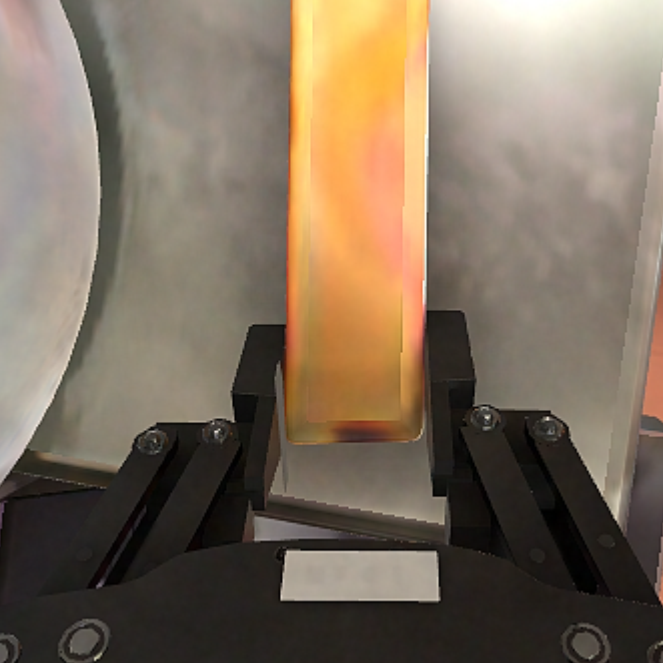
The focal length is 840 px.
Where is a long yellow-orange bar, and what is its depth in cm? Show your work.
Pixel: (345, 349)
Edges: (288, 127), (428, 129)
Size in the image = sqrt((428 - 288)^2 + (129 - 127)^2) = 140 px
Physical size ≈ 2.6 cm
Distance from the camera = focal length * physical size / size in the image = 840 * 2.6 / 140 = 15.6 cm
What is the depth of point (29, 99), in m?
0.127
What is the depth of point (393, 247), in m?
0.155
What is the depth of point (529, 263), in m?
0.191
